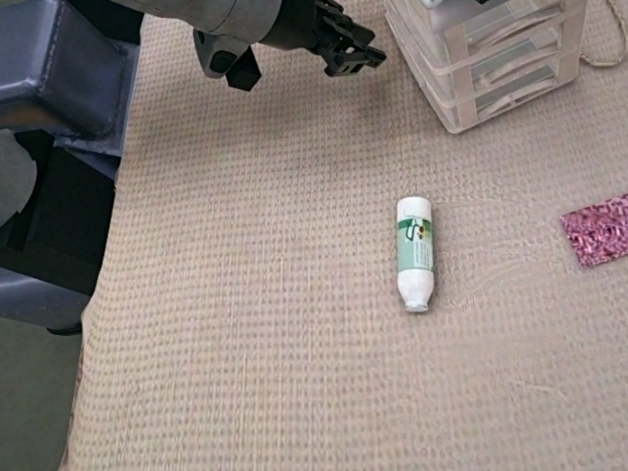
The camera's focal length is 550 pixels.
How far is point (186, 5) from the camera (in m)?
0.47
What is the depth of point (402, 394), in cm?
52.7
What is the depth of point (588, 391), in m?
0.49
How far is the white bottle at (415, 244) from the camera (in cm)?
55.5
